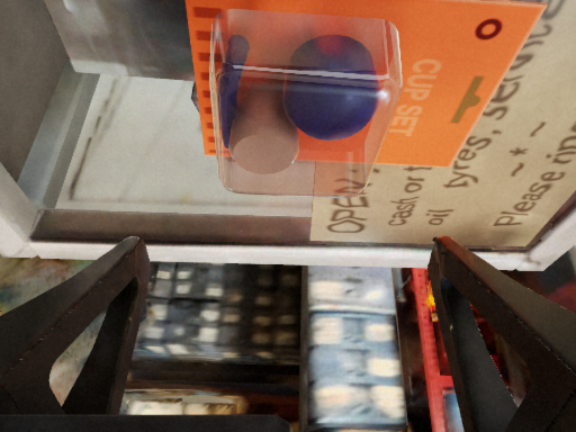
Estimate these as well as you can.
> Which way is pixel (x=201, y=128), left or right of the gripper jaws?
left
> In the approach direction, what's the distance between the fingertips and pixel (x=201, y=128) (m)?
0.072 meters
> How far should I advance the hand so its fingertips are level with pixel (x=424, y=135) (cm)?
7.4 centimeters
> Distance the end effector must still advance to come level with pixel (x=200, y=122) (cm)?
7.1 centimeters
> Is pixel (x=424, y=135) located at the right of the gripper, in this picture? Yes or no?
yes
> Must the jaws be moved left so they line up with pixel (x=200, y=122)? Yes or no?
yes
